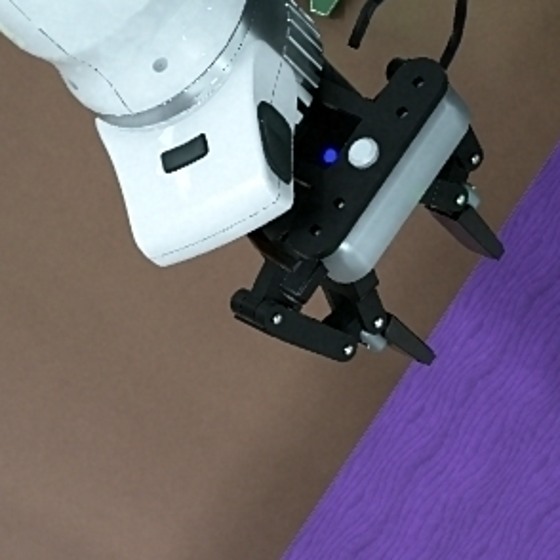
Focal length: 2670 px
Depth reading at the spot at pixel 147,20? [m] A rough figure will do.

Roughly 1.0 m from the viewpoint.

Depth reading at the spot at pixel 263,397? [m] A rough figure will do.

Roughly 1.7 m from the viewpoint.

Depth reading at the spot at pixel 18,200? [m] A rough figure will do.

Roughly 1.8 m from the viewpoint.

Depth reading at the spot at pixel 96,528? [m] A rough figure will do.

Roughly 1.7 m from the viewpoint.

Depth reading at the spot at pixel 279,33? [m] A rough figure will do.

Roughly 1.1 m from the viewpoint.

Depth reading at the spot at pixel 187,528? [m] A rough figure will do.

Roughly 1.7 m from the viewpoint.

